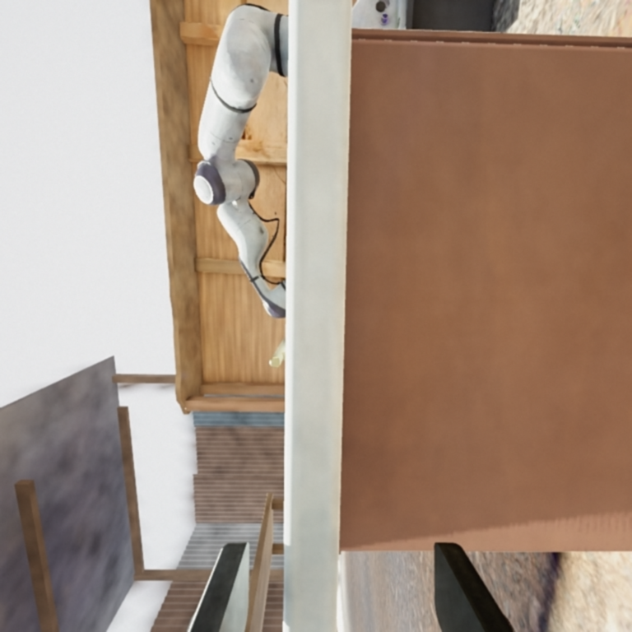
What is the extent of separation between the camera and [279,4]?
1.101 m

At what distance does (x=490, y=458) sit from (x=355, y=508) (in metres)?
0.061

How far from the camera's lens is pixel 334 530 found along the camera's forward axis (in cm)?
7.8

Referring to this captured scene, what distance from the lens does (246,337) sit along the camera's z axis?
132.3 cm

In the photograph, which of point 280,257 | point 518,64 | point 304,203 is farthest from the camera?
point 280,257

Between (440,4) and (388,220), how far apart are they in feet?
2.670

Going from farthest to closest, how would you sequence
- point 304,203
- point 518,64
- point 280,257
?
point 280,257, point 518,64, point 304,203

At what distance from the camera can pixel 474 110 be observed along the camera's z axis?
0.115 meters

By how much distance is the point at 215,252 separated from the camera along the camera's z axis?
1.257 m

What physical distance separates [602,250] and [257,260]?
0.933m

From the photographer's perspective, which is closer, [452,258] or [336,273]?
[336,273]

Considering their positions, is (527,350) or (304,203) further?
(527,350)

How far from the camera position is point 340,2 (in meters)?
0.068

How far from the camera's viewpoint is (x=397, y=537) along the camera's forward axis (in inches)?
5.04

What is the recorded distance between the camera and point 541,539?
0.423 feet

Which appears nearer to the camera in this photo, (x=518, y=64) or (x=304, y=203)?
(x=304, y=203)

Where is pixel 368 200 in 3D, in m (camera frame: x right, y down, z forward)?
(0.021, -0.046, 0.117)

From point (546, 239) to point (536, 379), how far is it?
2.27 inches

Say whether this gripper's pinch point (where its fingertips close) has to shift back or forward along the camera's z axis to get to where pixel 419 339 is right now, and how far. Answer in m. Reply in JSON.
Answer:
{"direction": "forward", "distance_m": 0.032}

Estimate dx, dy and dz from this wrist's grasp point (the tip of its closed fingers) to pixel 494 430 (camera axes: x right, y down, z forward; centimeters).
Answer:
(6.8, -2.7, 3.5)

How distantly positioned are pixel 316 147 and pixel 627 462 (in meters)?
0.178

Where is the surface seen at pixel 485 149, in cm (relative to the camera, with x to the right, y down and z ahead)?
(6.7, -6.6, 11.6)

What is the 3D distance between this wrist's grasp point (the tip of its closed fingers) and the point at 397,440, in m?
0.050

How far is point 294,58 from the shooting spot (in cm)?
6.9

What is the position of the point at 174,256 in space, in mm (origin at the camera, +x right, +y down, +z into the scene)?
(-503, -211, 1047)

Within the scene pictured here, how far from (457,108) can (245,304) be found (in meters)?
1.237

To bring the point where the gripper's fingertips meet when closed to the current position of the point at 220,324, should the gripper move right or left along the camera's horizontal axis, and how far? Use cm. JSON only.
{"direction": "left", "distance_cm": 42.9}
